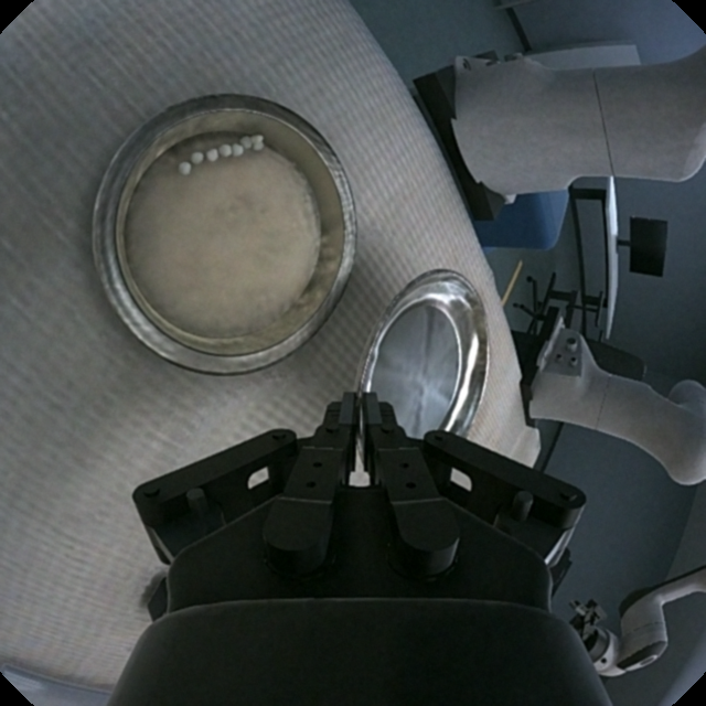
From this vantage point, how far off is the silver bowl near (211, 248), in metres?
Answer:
Its depth is about 0.142 metres.
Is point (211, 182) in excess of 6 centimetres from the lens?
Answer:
Yes.
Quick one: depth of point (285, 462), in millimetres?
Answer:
I'd say 104 millimetres.
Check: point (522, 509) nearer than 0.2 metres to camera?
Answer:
Yes.
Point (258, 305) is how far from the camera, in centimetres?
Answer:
16.6 centimetres from the camera.
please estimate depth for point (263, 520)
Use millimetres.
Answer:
69 millimetres from the camera.
